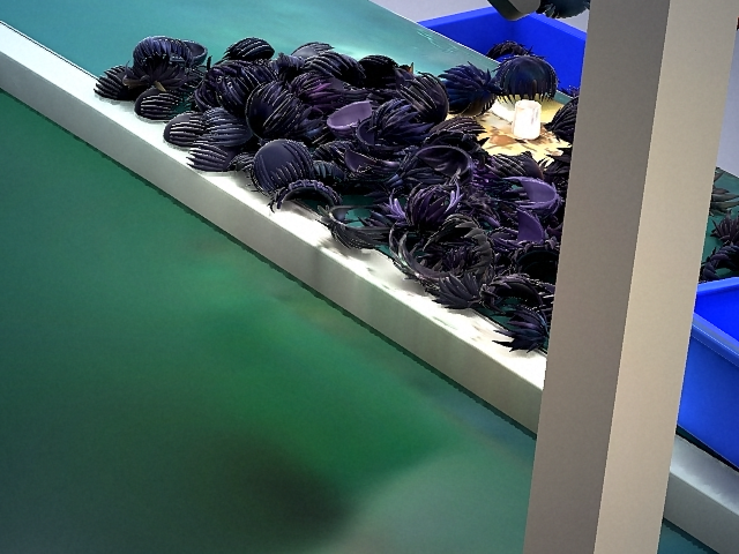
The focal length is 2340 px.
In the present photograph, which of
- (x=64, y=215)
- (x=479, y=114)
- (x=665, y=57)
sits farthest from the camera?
(x=479, y=114)

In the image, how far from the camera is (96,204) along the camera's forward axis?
2.04 metres

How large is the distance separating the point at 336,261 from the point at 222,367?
0.16m

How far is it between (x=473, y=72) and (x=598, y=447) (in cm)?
109.5

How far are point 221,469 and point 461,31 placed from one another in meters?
1.11

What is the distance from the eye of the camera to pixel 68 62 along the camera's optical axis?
2.24 metres

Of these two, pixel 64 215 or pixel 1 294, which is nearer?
pixel 1 294

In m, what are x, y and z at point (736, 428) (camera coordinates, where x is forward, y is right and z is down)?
(1.613, 0.253, 0.105)

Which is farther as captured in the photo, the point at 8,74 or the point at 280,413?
the point at 8,74

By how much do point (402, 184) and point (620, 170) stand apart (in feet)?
3.19

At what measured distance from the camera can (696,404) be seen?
1.65 metres

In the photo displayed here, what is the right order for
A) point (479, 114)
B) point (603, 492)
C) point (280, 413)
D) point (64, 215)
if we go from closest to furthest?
1. point (603, 492)
2. point (280, 413)
3. point (64, 215)
4. point (479, 114)

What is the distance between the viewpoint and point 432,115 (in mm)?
2054

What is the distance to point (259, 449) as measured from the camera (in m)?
1.67

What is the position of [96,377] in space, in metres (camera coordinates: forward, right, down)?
(1.751, -0.204, 0.076)

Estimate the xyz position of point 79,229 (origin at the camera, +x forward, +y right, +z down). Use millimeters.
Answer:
(1989, -247, -41)

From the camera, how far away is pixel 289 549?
1.55m

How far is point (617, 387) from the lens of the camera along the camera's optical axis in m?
1.07

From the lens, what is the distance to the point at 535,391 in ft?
5.63

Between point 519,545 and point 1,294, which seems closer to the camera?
point 519,545

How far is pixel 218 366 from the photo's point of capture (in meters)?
1.78

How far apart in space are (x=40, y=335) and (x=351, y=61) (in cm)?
44.0

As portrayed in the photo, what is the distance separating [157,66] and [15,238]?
0.26 metres
